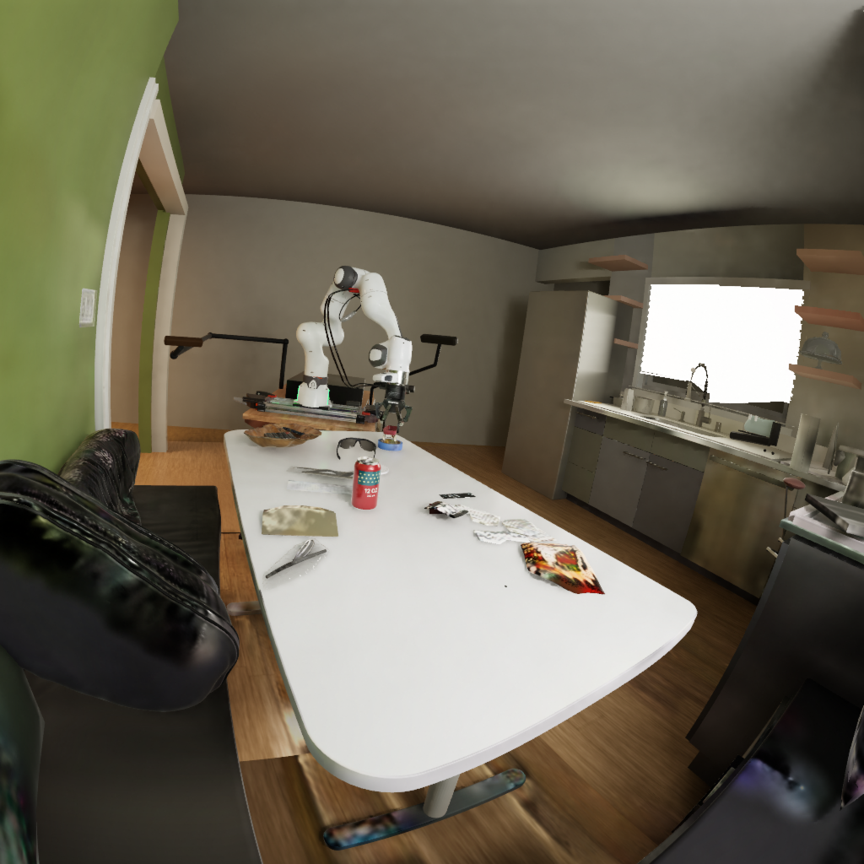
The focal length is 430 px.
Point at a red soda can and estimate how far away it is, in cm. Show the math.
Position in the image: (364, 499)
Endpoints: (363, 510), (368, 456)
Apparent size = √((368 - 363)² + (510 - 456)²) = 54 px
Real size ≈ 13.3 cm
Depth = focal length × real size / apparent size = 430 × 13.3 / 54 = 105.9 cm
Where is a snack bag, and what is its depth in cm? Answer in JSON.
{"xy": [575, 578], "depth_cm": 79.6}
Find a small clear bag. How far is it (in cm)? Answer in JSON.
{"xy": [312, 555], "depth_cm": 76.3}
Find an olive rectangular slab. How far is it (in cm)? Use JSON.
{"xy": [310, 527], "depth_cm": 87.9}
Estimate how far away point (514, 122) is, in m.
2.015
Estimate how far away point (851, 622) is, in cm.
61.3
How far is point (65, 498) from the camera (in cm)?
50.5
